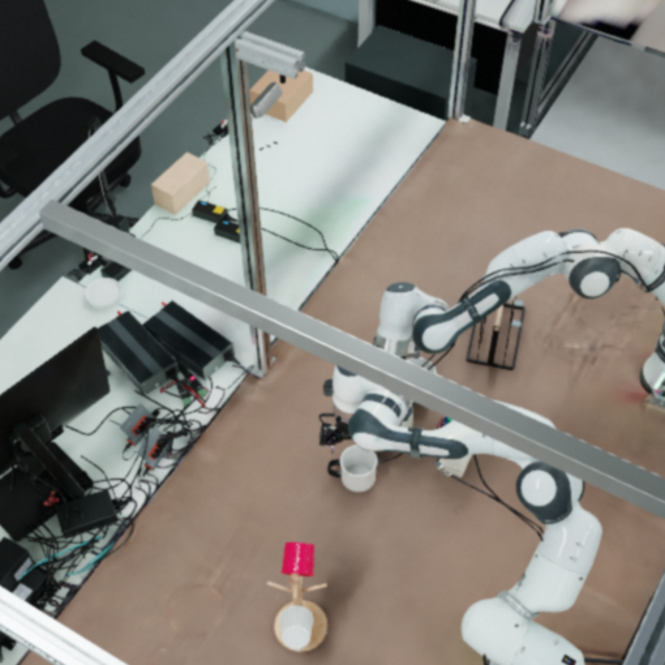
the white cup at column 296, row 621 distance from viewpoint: 240 centimeters
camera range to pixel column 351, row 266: 327 centimeters
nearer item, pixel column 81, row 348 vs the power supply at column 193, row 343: pixel column 81, row 348
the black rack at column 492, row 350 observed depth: 298 centimeters
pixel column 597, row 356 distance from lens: 305 centimeters
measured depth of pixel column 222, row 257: 331 centimeters
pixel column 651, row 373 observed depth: 296 centimeters
